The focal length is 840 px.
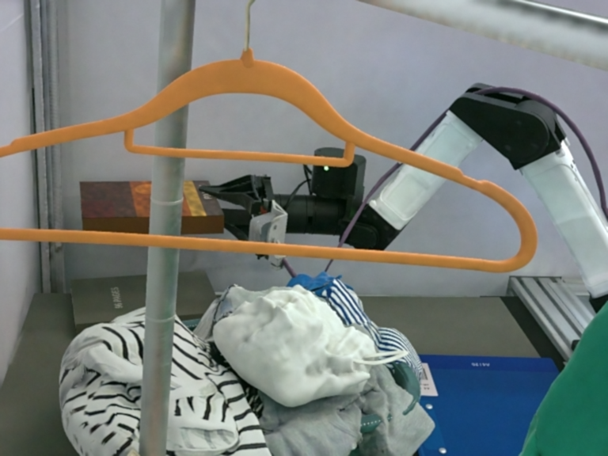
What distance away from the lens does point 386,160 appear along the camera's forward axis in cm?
129.7

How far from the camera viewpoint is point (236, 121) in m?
1.24

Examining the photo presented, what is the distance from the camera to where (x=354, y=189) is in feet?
3.81

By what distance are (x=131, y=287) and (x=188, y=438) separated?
482 mm

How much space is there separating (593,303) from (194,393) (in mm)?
540

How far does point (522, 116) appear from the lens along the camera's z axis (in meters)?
1.01

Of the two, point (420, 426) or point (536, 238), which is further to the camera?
point (420, 426)

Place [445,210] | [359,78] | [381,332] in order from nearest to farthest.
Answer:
[381,332]
[359,78]
[445,210]

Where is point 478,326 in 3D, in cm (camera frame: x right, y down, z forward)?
(26.0, 14.7, 125.7)

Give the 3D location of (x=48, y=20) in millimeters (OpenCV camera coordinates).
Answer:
(-341, -278, 1129)

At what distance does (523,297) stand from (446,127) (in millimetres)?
407

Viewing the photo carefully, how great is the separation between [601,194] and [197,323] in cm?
52.1

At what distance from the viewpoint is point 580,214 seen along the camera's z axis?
1.05 metres

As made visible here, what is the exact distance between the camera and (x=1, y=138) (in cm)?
101.0

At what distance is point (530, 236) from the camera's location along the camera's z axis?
1.901 feet

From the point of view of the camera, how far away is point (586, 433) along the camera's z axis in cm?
42.2

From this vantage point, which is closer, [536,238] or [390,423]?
[536,238]
